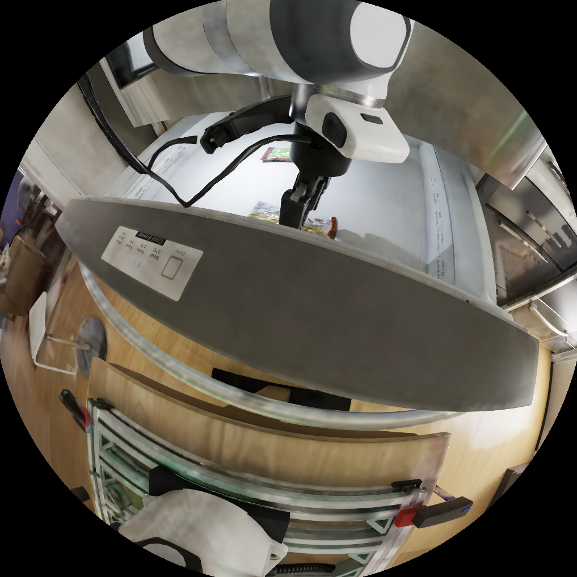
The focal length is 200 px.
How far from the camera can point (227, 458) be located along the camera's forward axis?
0.615 ft

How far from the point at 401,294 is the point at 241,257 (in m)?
0.12

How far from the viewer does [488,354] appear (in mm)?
108

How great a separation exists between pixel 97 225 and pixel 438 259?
53.1 cm

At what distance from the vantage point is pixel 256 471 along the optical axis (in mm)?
180

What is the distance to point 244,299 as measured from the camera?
14.0 cm

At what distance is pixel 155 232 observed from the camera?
17.0 centimetres

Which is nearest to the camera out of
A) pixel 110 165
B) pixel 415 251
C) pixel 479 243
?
pixel 479 243

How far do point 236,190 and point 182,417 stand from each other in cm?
41.8

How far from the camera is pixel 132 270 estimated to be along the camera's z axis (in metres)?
0.16

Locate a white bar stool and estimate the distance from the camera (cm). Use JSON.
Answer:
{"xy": [88, 343], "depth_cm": 96.2}

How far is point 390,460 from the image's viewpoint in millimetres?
172

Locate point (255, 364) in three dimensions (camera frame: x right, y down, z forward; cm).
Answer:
(-2.1, 4.9, 12.4)

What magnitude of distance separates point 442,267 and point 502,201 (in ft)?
1.47

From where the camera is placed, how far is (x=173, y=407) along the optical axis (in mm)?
214

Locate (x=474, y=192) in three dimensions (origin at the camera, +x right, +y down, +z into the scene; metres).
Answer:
(0.381, -0.198, 0.262)

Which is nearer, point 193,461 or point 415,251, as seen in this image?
point 193,461
